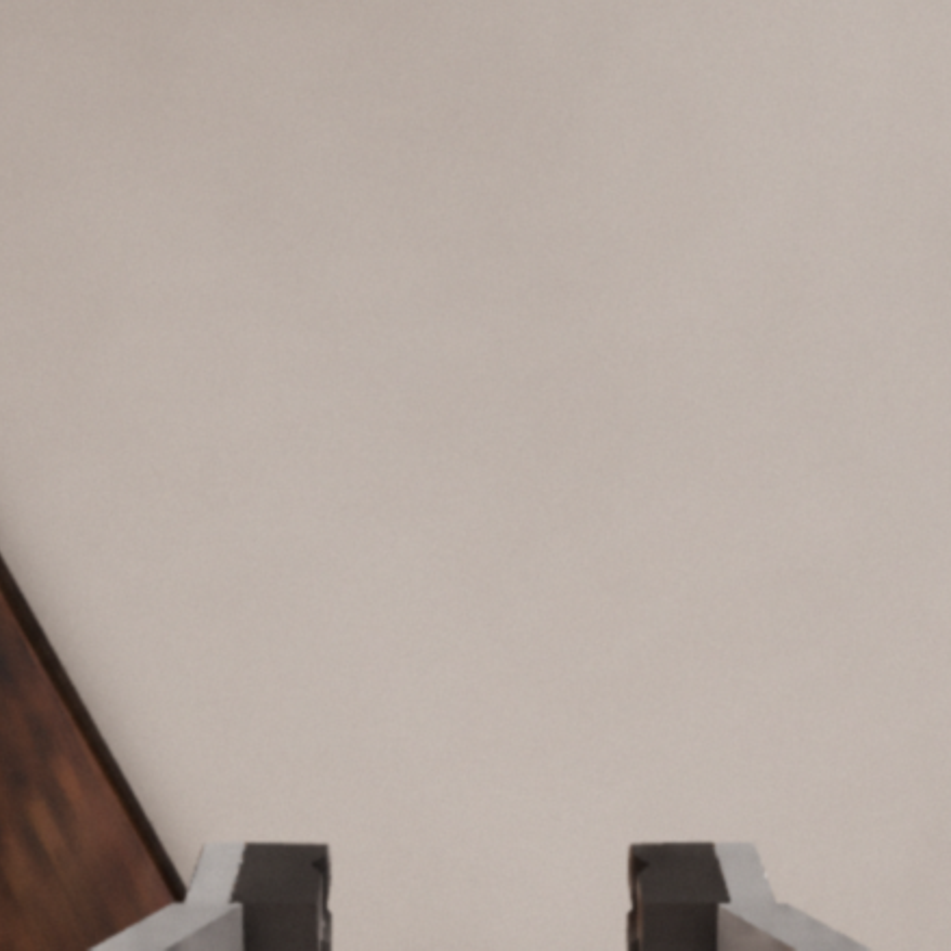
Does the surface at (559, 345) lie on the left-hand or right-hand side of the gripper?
Right, as far as I can tell.

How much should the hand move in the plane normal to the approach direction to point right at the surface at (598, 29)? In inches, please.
Move 1.0in to the right and 3.9in up.

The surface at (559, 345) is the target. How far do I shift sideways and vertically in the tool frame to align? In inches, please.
Go 0.7in to the right and 1.3in up.

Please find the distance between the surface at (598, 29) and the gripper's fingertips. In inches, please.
About 8.2in.

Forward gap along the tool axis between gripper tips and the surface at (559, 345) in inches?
Roughly 6.8in.

